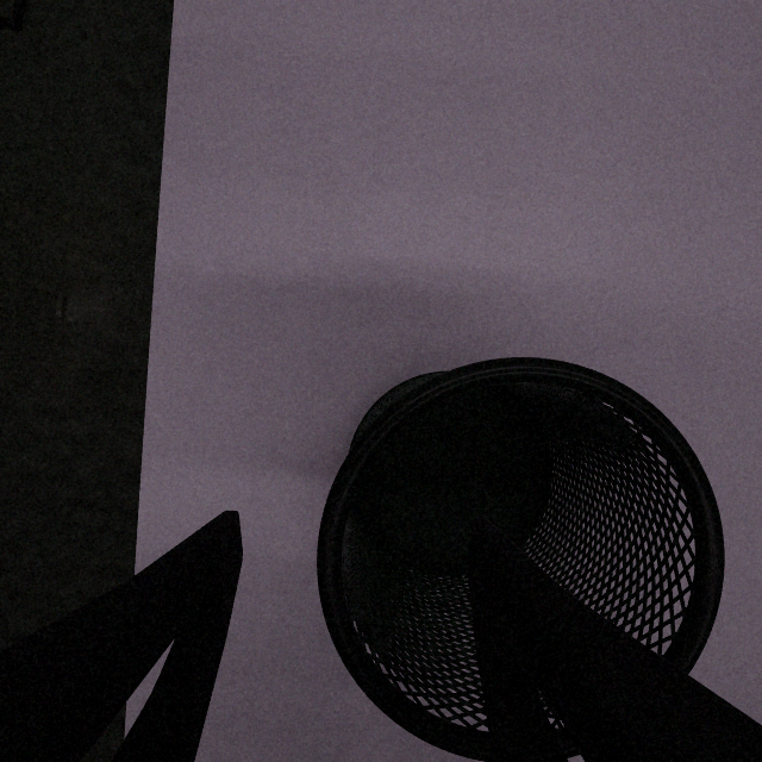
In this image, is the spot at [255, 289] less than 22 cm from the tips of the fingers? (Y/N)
Y

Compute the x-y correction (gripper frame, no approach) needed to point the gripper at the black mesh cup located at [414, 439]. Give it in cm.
Right 2 cm, then down 3 cm

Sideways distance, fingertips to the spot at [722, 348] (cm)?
Right 15 cm

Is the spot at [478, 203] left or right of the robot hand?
Right

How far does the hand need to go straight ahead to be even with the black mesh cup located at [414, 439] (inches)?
Roughly 3 in

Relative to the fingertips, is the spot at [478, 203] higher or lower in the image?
Higher

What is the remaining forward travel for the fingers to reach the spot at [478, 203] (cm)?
Roughly 13 cm

